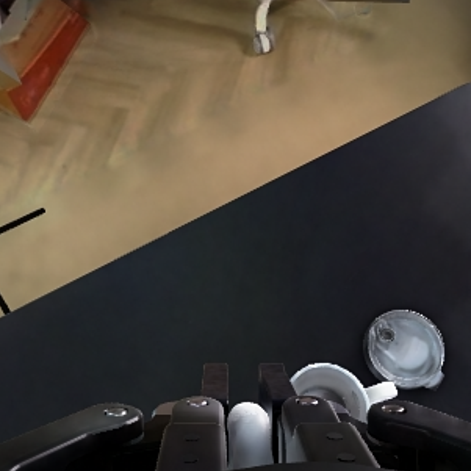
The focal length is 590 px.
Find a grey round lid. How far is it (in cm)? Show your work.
Pixel: (407, 348)
Edge pixels: (363, 349), (444, 349)
Apparent size = 444 - 363 = 81 px
True size: about 9.4 cm
Distance = focal length * true size / apparent size = 590 * 9.4 / 81 = 68.5 cm
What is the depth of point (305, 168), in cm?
82.3
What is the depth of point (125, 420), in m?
0.125
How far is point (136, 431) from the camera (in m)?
0.126
